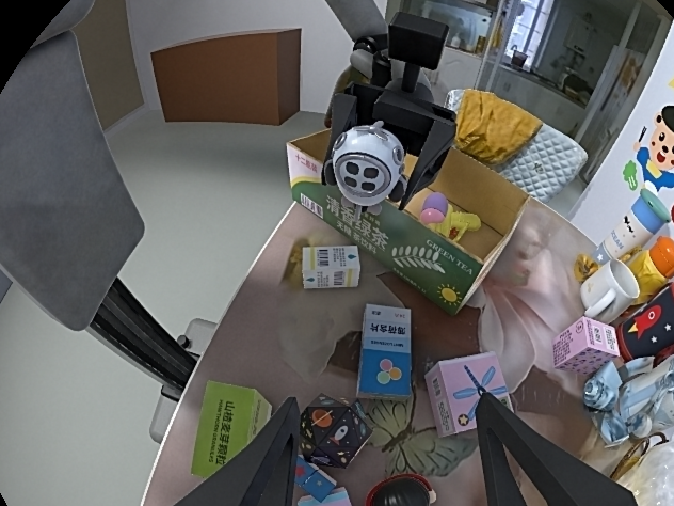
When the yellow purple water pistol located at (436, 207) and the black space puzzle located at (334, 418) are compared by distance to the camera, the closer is the black space puzzle.
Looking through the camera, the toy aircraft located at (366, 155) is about 15.8cm away.
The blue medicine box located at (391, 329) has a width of 5.1cm.
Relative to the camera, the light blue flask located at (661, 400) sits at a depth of 20.1cm.
